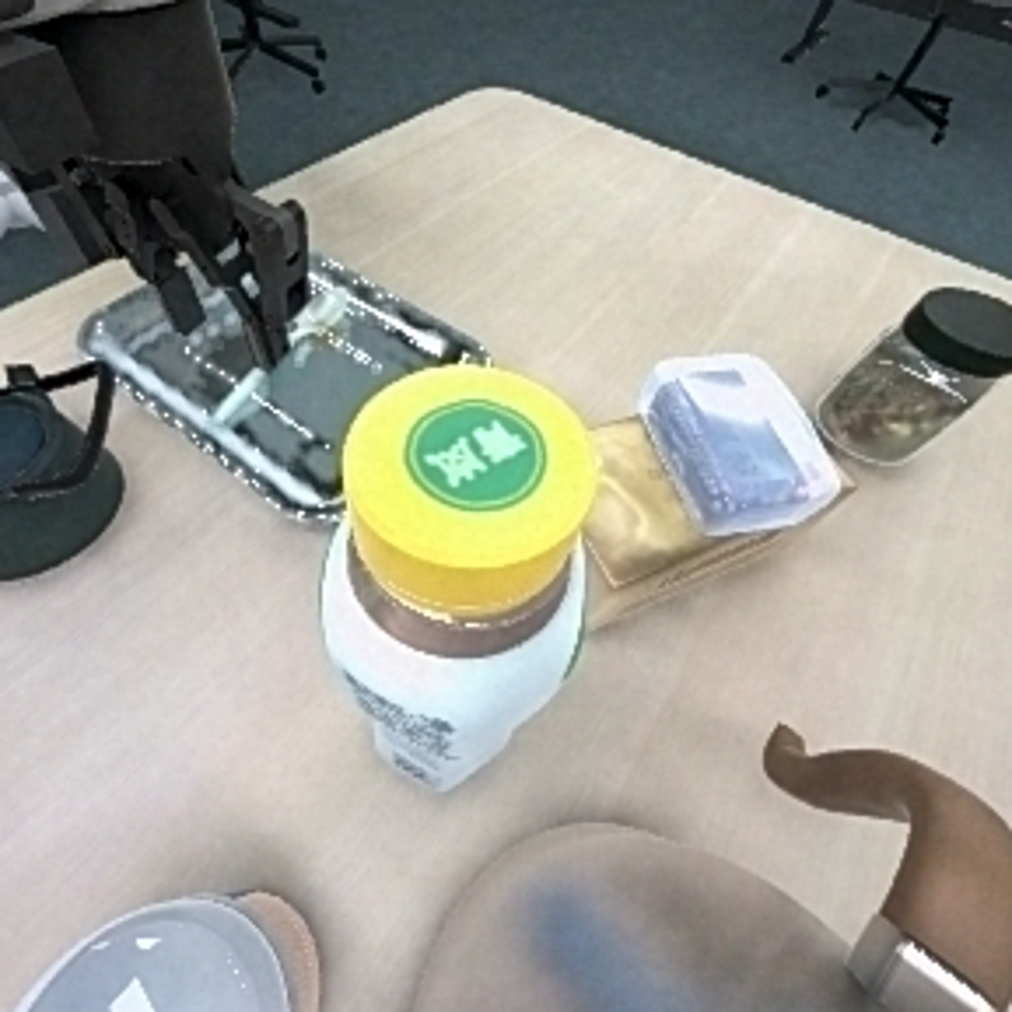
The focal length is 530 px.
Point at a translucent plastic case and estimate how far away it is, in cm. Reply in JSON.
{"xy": [698, 411], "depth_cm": 24.8}
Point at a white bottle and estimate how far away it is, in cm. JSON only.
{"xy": [506, 660], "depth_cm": 9.5}
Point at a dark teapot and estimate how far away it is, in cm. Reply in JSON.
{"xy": [40, 527], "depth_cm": 26.4}
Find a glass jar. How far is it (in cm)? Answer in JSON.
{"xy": [919, 404], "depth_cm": 31.5}
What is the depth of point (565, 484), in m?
0.077
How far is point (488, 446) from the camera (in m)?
0.080
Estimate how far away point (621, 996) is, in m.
0.114
